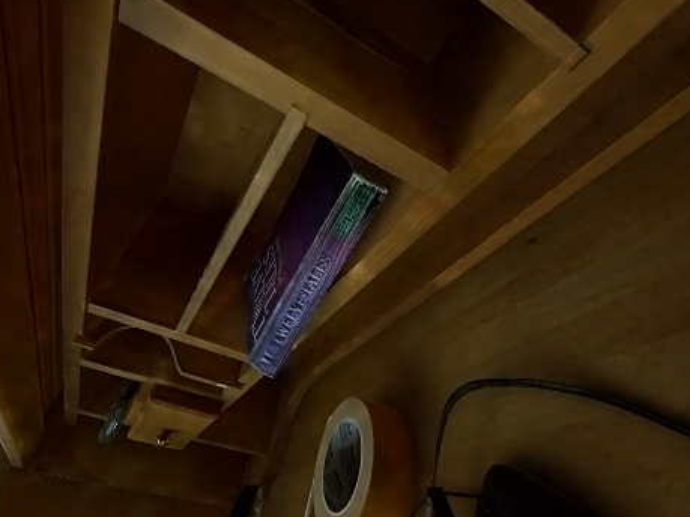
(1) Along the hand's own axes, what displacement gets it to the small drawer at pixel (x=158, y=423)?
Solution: 242 millimetres to the left, then 113 millimetres down, then 316 millimetres forward
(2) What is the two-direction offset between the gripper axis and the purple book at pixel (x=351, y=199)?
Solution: 4 millimetres to the right, then 140 millimetres up
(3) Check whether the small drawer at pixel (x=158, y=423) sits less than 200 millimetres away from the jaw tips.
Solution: no
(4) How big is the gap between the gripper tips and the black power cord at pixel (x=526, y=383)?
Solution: 160 millimetres
